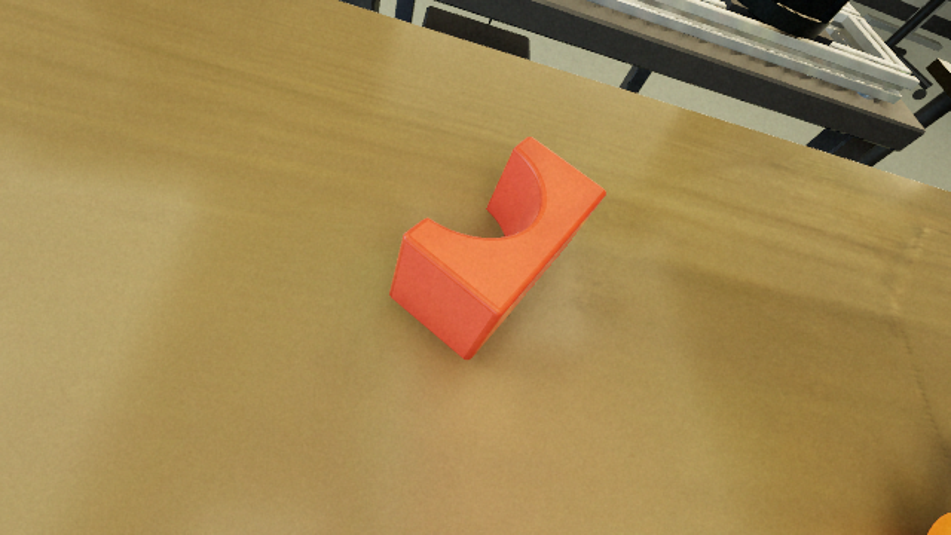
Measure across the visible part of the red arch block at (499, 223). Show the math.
Real span ≈ 6.3 cm
Endpoints: (417, 320), (557, 155)
Apparent span = √((557 - 417)² + (320 - 155)²) = 216 px
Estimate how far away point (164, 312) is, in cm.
10.8
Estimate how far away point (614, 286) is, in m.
0.15
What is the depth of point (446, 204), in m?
0.15
